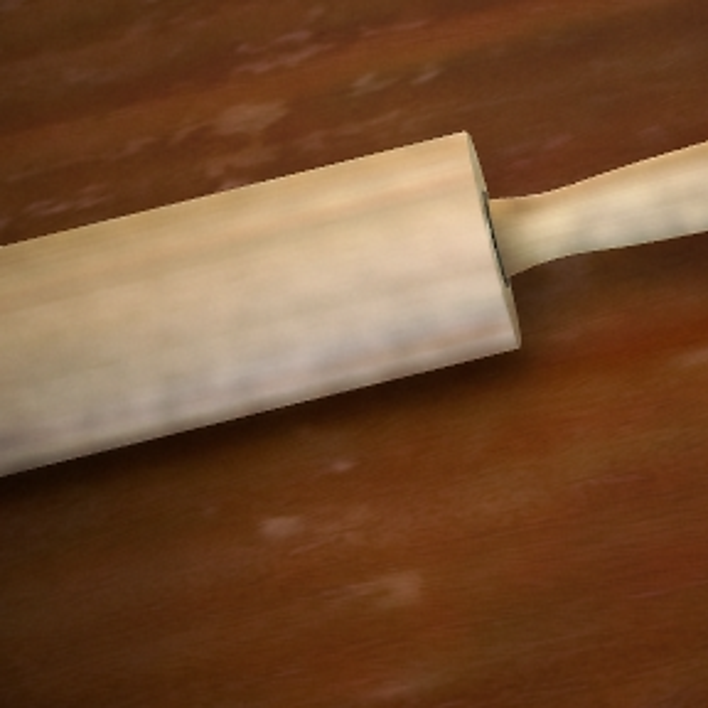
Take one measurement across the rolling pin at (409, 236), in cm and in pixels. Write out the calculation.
Physical size ≈ 5.7 cm
Edges: (388, 150), (442, 367)
Apparent size = sqrt((442 - 388)^2 + (367 - 150)^2) = 224 px
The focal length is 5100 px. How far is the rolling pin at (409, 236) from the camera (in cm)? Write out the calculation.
Depth = focal length * physical size / apparent size = 5100 * 5.7 / 224 = 129.8 cm
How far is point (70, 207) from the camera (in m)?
1.393
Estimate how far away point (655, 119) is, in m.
1.373
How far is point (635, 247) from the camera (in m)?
1.339
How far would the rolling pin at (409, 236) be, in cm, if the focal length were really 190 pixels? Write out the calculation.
Depth = focal length * physical size / apparent size = 190 * 5.7 / 224 = 4.8 cm
